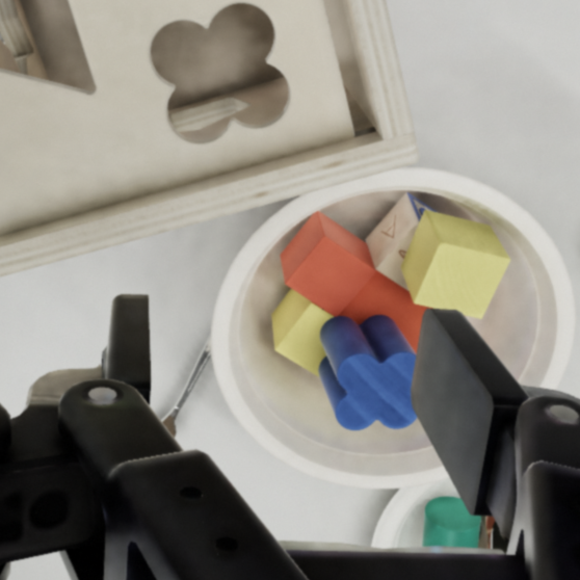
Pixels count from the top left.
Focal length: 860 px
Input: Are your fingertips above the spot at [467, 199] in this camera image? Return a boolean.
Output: False.
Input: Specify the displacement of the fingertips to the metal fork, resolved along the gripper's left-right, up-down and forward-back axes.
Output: Travel 0.0 inches to the left, 5.3 inches down and 9.2 inches forward.
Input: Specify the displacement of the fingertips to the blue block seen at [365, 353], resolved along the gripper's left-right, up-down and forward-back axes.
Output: Travel 2.5 inches to the right, 3.5 inches down and 6.2 inches forward.
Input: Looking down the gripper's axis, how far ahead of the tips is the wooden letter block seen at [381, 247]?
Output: Roughly 8.1 inches.
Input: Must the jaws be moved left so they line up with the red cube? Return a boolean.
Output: false
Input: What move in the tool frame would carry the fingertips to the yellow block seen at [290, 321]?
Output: The hand-frame displacement from the fingertips to the yellow block seen at [290, 321] is 1.5 inches to the right, 3.7 inches down and 8.0 inches forward.
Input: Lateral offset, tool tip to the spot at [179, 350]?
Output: It comes to 0.4 inches to the left.
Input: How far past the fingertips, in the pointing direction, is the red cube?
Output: It's 7.7 inches.
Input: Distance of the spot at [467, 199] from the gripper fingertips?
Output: Something like 8.1 inches.
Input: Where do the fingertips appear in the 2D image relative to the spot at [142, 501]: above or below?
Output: The fingertips appear above the spot at [142, 501] in the 2D image.
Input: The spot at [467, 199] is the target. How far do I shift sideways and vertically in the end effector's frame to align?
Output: The in-plane displacement from the gripper axis to the spot at [467, 199] amounts to 4.1 inches to the right and 1.1 inches down.
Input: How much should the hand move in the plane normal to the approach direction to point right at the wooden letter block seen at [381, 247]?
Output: To center the wooden letter block seen at [381, 247] on the tool axis, the gripper moves 3.1 inches to the right and 2.4 inches down.
